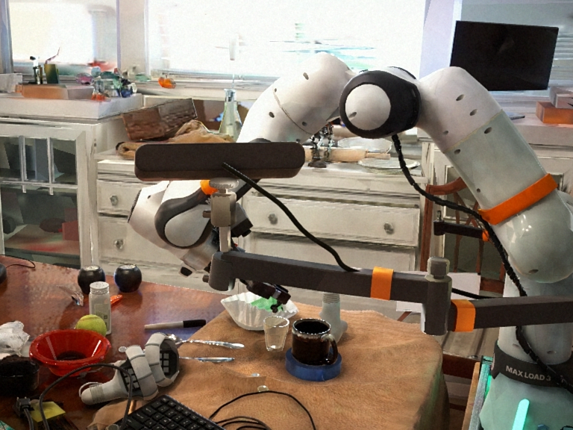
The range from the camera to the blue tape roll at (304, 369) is 4 feet.
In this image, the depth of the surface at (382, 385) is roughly 4 feet.
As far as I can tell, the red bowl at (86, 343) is 5 feet from the camera.
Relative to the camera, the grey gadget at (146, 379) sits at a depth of 4 feet.
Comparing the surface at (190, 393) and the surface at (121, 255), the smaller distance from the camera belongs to the surface at (190, 393).
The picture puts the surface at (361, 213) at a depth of 9 feet.
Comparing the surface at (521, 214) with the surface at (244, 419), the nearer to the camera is the surface at (521, 214).
